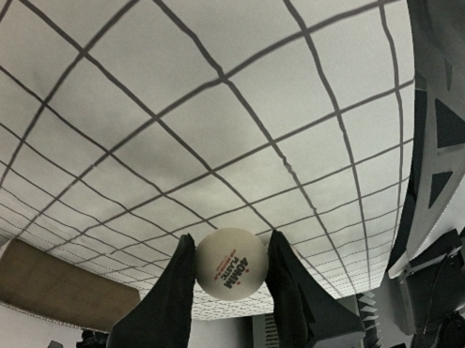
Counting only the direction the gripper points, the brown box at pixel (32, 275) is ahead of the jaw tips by 3.9 cm.
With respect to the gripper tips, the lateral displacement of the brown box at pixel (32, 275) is 23.9 cm to the left.
